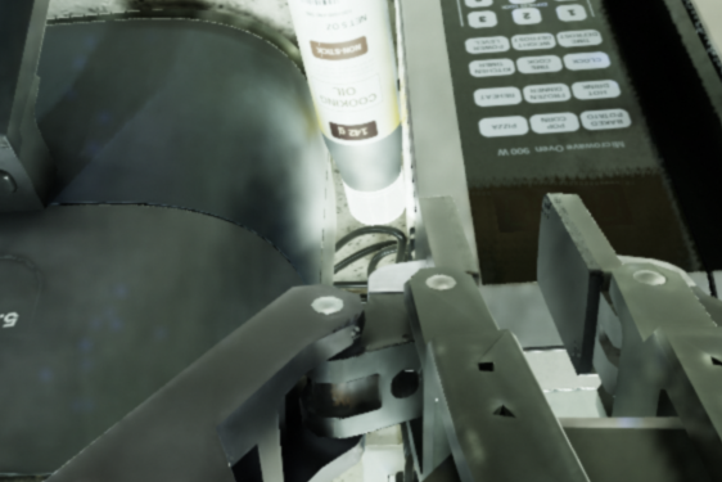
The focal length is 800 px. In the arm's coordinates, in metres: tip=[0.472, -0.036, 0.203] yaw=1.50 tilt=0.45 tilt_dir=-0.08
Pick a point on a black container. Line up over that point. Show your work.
Black container: pixel (9, 127)
Where the gripper would land: above the image
Error right in the image ≈ -0.176 m
Error up in the image ≈ -0.097 m
Image right, in the arm's axes = (cos(yaw), sin(yaw)) = (cos(1.50), sin(1.50)) = (0.071, 0.997)
Image up, in the arm's axes = (-sin(yaw), cos(yaw)) = (-0.997, 0.071)
Move = error right * image right + error up * image up = -0.176 * (0.071, 0.997) + (-0.097) * (-0.997, 0.071) = (0.084, -0.182) m
New position = tip + move = (0.472, -0.036) + (0.084, -0.182) = (0.556, -0.218) m
Distance to move = sqrt(0.084^2 + (-0.182)^2) = 0.200 m
Already lined up (within 0.02 m)? 0.200 >= 0.02, so no
